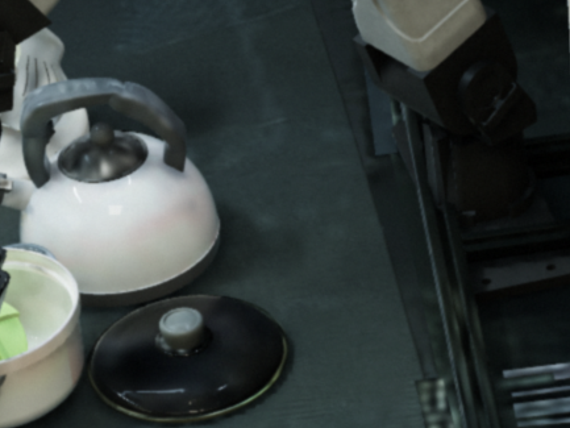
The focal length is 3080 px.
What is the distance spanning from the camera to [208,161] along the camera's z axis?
200.4 cm

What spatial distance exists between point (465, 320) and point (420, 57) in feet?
0.513

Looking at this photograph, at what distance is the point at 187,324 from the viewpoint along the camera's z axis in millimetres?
1807

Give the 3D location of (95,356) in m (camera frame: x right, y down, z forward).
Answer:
(-0.113, 0.084, 1.826)

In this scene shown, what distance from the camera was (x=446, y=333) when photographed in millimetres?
1814

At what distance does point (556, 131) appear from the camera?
6.531 ft

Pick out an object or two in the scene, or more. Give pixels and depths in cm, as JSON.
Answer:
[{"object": "black pot lid", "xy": [200, 341], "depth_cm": 181.6}, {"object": "round kitchenware", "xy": [124, 256], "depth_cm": 186.3}]

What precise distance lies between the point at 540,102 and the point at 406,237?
0.168m

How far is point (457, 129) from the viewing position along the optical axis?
1.841m

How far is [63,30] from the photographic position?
2.160 meters

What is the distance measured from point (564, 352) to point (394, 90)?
7.54 inches

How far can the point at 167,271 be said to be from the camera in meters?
1.877

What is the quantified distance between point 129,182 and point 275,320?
0.408ft

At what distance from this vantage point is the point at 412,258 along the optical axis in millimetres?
1891

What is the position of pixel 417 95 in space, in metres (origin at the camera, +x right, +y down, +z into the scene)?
(0.079, -0.070, 1.836)
